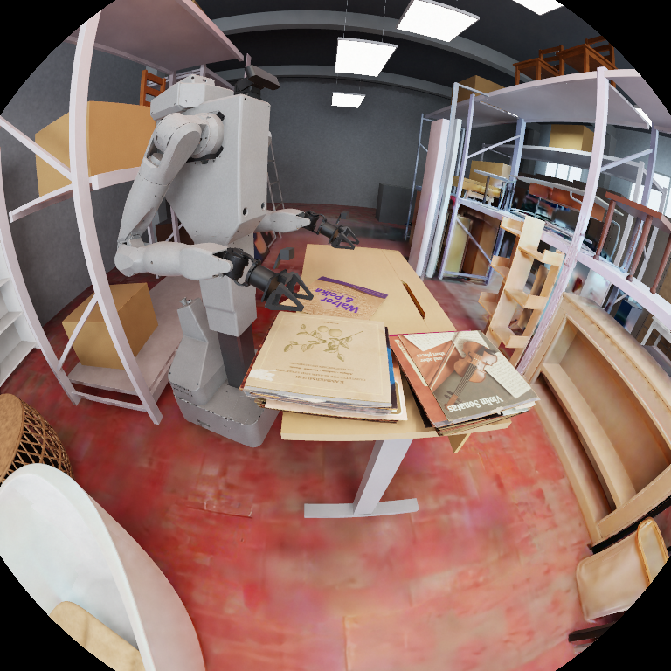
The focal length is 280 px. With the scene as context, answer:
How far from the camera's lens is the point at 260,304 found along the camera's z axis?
8.127 feet

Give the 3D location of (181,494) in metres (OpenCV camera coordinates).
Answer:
(-0.724, 0.749, 1.007)

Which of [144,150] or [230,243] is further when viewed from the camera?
[144,150]

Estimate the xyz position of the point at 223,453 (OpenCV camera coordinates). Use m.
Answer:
(-0.571, 0.598, 1.241)

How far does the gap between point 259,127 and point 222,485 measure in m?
1.461

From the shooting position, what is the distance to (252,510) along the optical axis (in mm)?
1017

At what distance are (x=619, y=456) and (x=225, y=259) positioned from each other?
2131 millimetres

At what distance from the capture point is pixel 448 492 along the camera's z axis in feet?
3.732

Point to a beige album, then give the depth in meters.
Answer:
(354, 365), 0.641 meters

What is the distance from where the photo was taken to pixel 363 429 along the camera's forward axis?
575 millimetres

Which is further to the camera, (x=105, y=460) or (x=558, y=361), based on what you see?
(x=558, y=361)

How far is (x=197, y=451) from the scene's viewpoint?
1.222 meters

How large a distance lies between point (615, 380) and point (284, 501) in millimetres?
1964

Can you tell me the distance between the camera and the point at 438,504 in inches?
42.74

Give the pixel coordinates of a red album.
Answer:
(415,380)

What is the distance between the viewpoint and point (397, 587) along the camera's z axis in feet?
2.503

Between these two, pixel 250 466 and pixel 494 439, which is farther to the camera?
pixel 494 439

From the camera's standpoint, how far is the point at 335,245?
1026 millimetres

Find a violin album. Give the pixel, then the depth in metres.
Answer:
(457, 374), 0.648 metres

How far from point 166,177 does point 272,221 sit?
0.519 meters
